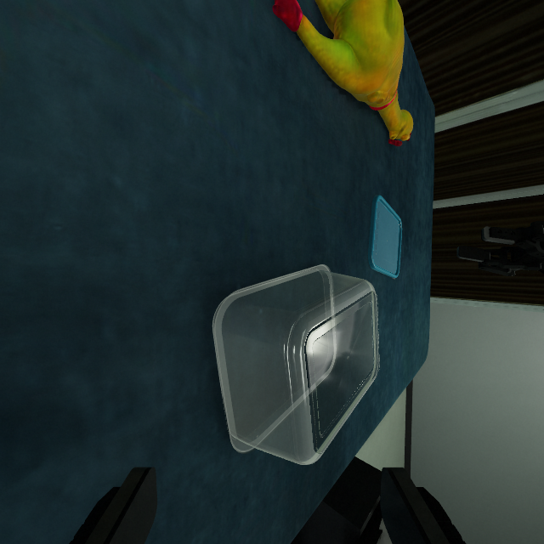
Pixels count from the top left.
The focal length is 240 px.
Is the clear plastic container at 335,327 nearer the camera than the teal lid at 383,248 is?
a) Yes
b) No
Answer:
a
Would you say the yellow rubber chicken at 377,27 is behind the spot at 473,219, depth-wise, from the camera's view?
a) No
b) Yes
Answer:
a
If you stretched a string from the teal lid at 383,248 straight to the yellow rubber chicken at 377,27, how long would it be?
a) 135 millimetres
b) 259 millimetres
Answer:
b
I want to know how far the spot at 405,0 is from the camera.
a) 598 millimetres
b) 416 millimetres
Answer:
a
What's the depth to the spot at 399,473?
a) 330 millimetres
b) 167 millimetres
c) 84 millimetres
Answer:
c
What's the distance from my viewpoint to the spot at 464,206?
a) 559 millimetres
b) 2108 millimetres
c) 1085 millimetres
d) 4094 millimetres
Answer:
c
